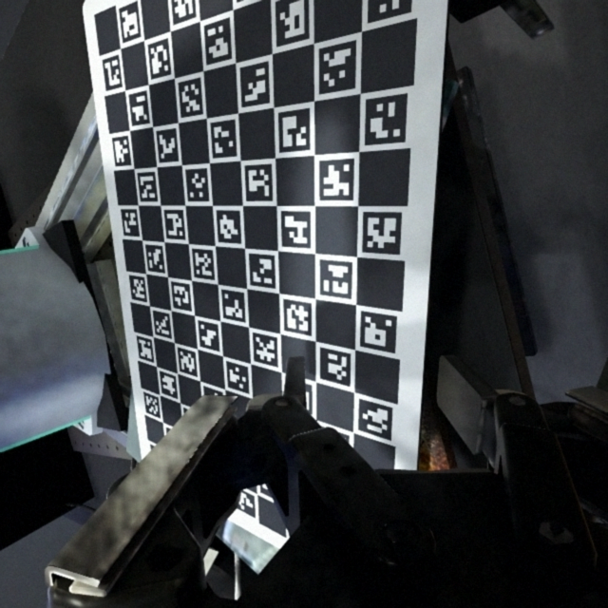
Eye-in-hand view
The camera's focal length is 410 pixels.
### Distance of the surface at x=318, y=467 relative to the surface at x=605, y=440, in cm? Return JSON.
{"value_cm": 7.9}

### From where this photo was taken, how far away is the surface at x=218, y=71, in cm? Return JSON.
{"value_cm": 18.2}

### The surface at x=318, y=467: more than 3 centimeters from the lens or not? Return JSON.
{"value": true}

